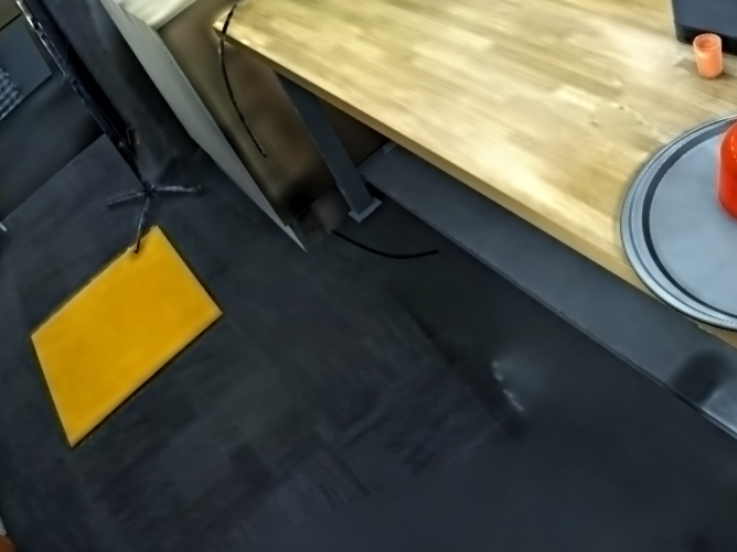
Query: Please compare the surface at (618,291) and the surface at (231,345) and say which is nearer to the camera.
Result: surface at (618,291)
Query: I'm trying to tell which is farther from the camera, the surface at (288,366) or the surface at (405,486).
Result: surface at (288,366)
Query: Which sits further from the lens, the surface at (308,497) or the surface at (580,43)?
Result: surface at (308,497)
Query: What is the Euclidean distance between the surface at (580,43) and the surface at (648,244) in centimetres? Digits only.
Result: 43
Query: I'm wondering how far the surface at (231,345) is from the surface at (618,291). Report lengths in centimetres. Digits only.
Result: 107
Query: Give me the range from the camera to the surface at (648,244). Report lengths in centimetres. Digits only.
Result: 75
